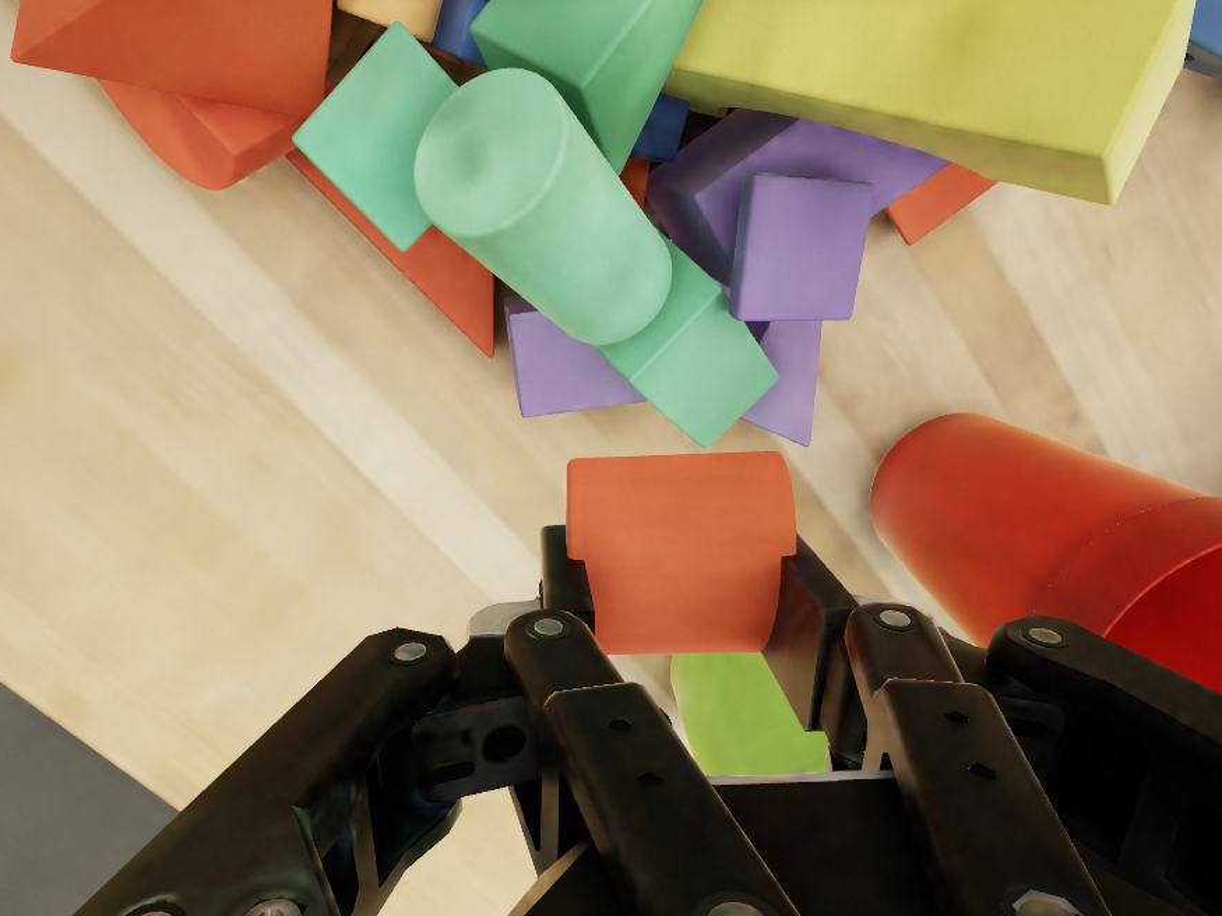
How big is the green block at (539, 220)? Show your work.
Actual span ≈ 7.7 cm
Edges: (450, 95), (624, 339)
Apparent span = √((624 − 450)² + (339 − 95)²) = 300 px
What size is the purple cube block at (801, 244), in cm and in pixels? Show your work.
Actual span ≈ 3.7 cm
Edges: (793, 320), (809, 176)
Apparent span = √((809 − 793)² + (320 − 176)²) = 145 px
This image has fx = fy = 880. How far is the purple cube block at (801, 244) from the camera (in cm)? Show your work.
Distance = focal length × actual span ÷ apparent span = 880 × 3.7 ÷ 145 = 22.5 cm
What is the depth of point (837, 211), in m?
0.23
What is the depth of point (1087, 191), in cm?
22.1
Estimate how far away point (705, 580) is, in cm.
14.8
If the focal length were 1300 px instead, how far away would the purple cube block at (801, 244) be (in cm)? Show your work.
Distance = focal length × actual span ÷ apparent span = 1300 × 3.7 ÷ 145 = 33.2 cm
